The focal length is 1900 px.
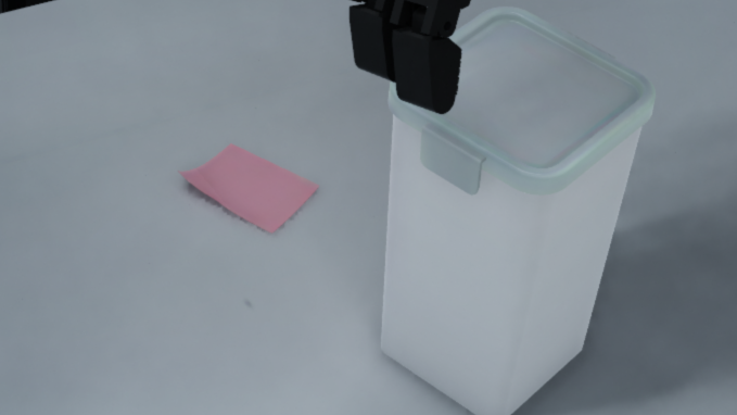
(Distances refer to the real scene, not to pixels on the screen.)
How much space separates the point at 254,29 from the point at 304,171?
0.136 meters

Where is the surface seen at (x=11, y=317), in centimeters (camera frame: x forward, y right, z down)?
(101.1, -19.0, 5.9)

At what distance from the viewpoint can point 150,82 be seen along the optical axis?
45.74 inches

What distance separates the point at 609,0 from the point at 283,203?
11.75 inches

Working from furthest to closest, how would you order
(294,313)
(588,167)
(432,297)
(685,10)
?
(685,10) > (294,313) > (432,297) > (588,167)

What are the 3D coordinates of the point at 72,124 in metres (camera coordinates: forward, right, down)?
(1.128, -0.176, -0.049)

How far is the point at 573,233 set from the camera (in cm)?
91.1

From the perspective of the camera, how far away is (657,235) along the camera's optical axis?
43.01 inches

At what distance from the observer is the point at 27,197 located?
1.080 m

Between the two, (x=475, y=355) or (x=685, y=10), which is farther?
(x=685, y=10)

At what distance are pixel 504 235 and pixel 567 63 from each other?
0.305 ft

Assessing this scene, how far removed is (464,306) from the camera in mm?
938

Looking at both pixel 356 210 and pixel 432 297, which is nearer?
pixel 432 297

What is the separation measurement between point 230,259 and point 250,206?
0.042 m

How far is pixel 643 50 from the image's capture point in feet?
3.999

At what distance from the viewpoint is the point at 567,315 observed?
969 millimetres

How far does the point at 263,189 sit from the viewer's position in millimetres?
1095
